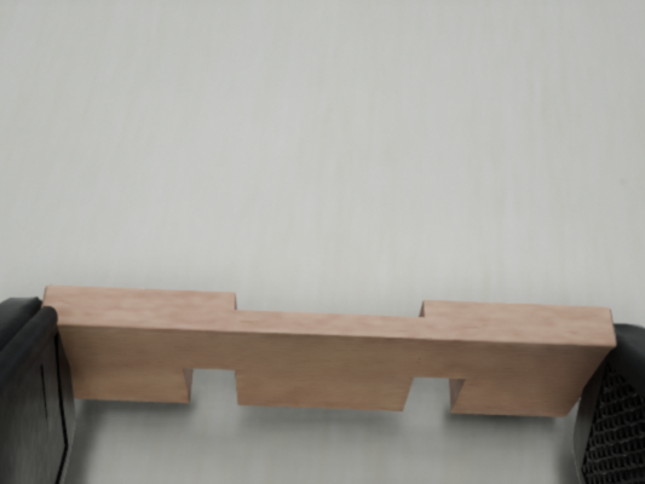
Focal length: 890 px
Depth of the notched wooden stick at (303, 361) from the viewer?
~4.7 in
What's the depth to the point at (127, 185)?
~6.4 in
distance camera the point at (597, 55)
~7.2 in
